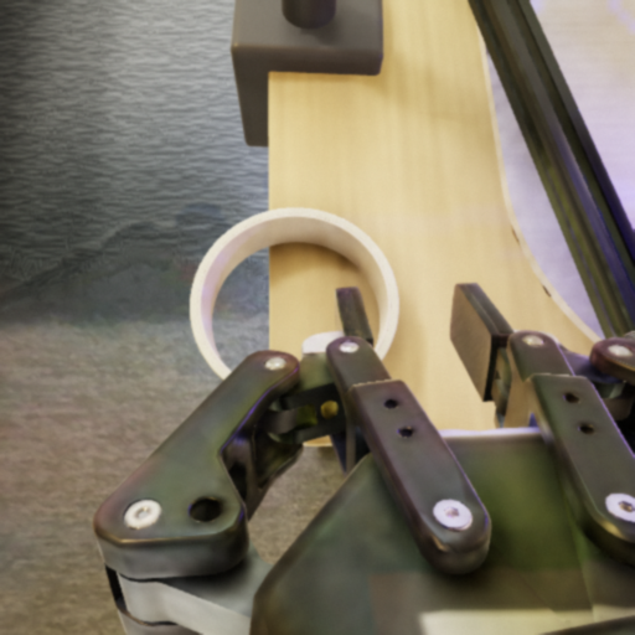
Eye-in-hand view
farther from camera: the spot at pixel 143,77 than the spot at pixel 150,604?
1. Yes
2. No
1. Yes
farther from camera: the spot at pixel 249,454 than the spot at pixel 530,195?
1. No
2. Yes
1. No
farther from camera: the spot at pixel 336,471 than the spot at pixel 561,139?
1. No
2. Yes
2. Yes
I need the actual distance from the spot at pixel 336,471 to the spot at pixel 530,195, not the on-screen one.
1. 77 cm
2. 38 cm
1. 77 cm
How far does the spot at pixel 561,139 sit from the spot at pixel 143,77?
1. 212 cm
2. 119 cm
2. 119 cm
